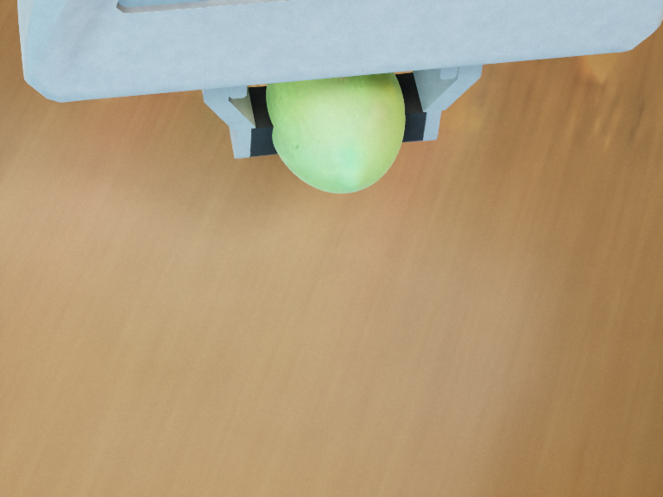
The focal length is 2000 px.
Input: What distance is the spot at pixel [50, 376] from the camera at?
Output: 656 mm
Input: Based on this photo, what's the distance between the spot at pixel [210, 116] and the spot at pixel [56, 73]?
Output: 134 mm
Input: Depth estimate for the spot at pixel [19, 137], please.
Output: 717 mm
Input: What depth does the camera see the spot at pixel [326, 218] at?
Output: 701 mm
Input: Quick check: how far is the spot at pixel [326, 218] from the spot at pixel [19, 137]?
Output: 115 mm
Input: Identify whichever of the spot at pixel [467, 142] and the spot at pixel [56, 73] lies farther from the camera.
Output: the spot at pixel [467, 142]
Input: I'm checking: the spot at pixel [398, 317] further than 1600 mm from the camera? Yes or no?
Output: no
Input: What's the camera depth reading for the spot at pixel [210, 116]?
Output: 727 mm
